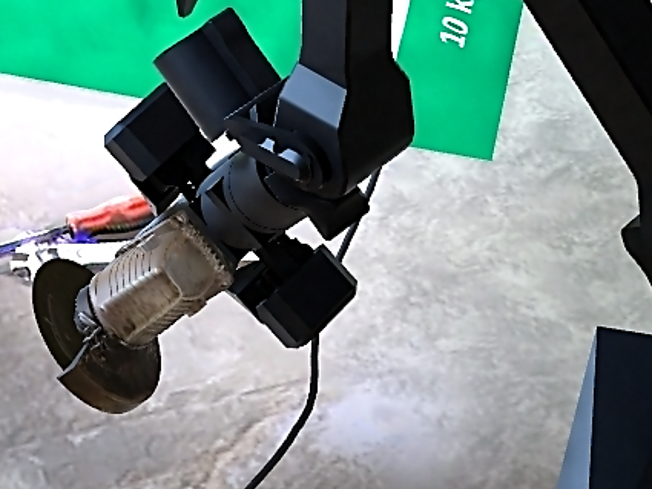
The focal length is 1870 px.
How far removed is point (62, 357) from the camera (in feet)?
3.940

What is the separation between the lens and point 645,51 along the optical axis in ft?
2.872

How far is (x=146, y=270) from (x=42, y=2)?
0.734 m

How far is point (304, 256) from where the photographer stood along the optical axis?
1223 mm

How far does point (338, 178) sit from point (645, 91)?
223 mm

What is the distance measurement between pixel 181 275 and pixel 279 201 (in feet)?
0.424

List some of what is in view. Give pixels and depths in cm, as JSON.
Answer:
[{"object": "red handled screwdriver", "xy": [121, 221], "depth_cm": 163.4}, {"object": "angle grinder", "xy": [121, 351], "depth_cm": 123.2}]

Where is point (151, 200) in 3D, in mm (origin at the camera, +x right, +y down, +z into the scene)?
(-113, -29, 1211)

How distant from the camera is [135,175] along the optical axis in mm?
1198

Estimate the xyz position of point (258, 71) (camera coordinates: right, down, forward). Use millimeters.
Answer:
(-39, -101, 1091)

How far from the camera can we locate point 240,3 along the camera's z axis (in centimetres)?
187.1

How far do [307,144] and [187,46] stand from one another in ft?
0.362

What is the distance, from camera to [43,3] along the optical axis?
1855mm

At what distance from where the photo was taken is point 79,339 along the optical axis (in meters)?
1.226

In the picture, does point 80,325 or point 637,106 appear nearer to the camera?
point 637,106

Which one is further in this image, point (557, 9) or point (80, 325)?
point (80, 325)

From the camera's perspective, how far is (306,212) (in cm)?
109.9
